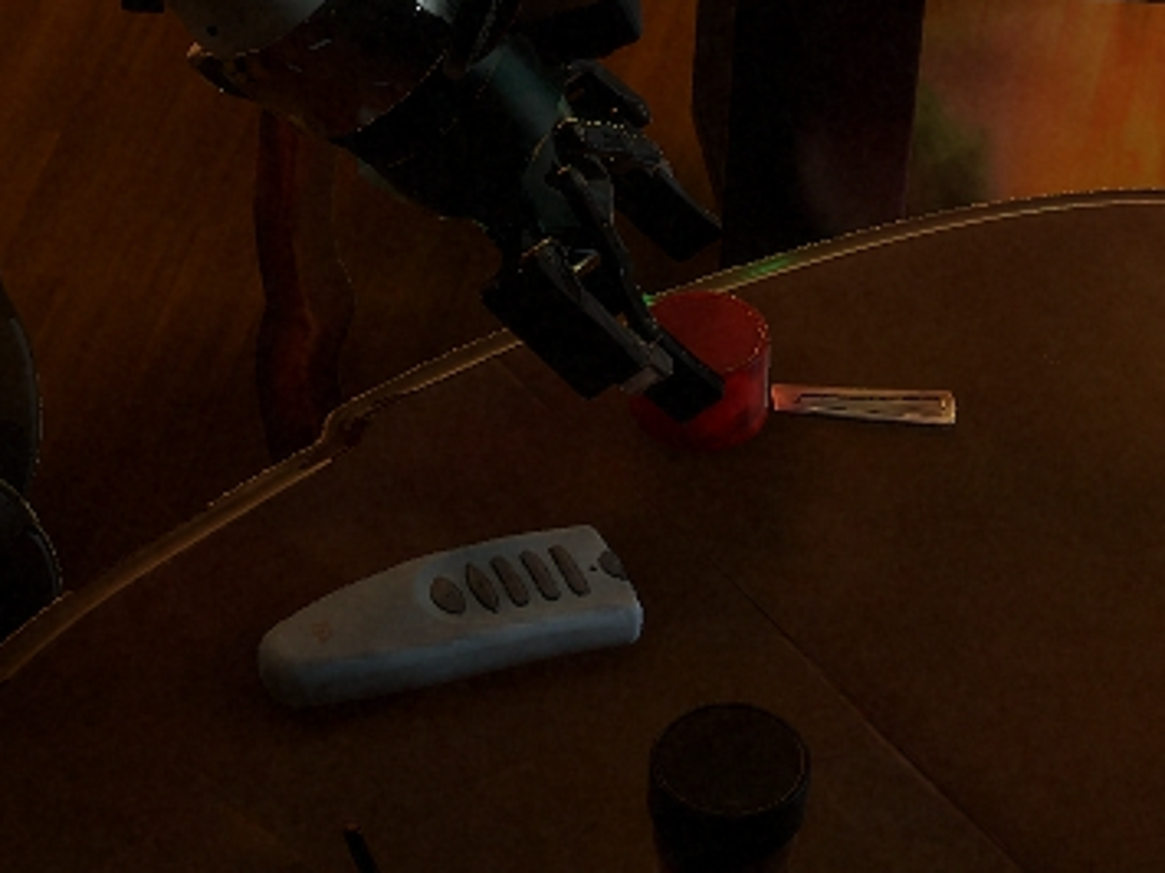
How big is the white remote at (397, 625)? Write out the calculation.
Real size ≈ 13.1 cm
Edge pixels: (259, 655), (629, 577)
Size in pixels = √((629 − 259)² + (655 − 577)²) = 378 px
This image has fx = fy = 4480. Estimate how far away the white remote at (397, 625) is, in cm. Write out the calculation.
Depth = focal length × real size / size in pixels = 4480 × 13.1 / 378 = 155.3 cm
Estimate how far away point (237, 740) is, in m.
1.512
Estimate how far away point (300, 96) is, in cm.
151.9
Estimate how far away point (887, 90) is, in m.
2.067
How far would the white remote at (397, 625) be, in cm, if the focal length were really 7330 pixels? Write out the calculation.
Depth = focal length × real size / size in pixels = 7330 × 13.1 / 378 = 254.0 cm
